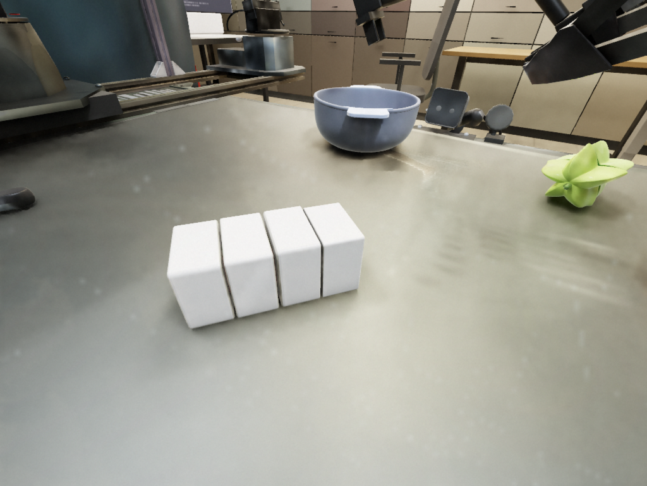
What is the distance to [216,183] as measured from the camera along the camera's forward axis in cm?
26.5

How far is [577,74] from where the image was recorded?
0.443 feet

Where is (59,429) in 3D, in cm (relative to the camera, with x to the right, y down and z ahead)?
(-9.5, 6.7, 10.5)

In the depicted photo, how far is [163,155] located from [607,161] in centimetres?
42.1

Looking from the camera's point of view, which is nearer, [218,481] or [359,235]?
[218,481]

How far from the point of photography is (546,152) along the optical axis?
351 mm

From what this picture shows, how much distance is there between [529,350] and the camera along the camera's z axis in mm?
134

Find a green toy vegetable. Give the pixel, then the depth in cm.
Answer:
(580, 189), 22.4 cm

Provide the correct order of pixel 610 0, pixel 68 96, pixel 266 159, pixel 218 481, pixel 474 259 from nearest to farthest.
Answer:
1. pixel 218 481
2. pixel 610 0
3. pixel 474 259
4. pixel 266 159
5. pixel 68 96

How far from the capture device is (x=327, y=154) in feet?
1.075

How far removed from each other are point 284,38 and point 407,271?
71.3 cm

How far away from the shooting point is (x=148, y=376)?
121mm

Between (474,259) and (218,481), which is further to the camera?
(474,259)

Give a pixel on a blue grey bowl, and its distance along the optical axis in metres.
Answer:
[368, 105], 0.383 metres

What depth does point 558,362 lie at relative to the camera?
0.425 ft

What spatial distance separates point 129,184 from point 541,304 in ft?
1.054

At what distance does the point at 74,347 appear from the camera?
0.430 feet

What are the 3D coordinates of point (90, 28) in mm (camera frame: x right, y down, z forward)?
(-433, -398, 539)

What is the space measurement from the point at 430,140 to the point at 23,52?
1.574ft
